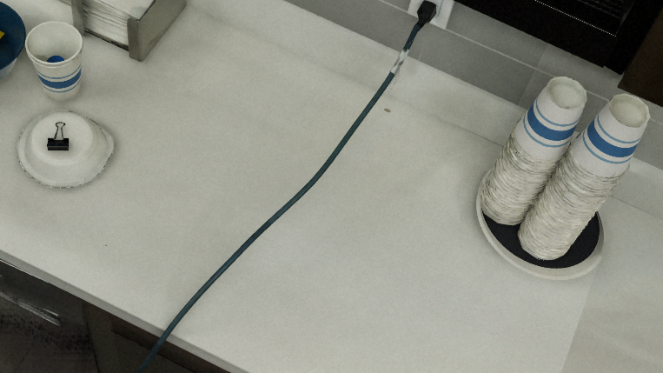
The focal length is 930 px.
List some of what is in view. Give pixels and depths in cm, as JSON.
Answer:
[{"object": "metal napkin holder", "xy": [139, 43], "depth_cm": 162.8}, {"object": "tall paper cup stacks", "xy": [542, 133], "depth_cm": 135.8}, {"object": "tray", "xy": [573, 263], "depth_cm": 153.8}]

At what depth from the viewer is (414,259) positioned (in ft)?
5.037

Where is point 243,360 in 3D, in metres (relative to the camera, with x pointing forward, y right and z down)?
(1.407, -0.133, 0.264)

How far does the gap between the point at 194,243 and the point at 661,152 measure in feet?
2.583

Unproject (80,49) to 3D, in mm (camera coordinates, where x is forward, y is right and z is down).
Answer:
(1518, -406, -222)

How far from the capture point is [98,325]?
5.072ft

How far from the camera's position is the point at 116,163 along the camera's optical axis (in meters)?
1.559

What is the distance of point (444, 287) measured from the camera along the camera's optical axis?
151.5cm

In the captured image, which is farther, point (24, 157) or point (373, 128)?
point (373, 128)

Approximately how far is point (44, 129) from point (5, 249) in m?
0.206

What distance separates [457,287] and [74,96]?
72.9cm

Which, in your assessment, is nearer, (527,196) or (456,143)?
(527,196)

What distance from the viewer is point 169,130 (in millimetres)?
1606

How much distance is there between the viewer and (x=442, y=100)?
5.458ft

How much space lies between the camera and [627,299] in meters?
1.547

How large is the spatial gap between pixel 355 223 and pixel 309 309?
0.584 feet

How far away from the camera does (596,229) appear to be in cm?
158.4

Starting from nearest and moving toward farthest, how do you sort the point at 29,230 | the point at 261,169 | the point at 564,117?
the point at 564,117
the point at 29,230
the point at 261,169
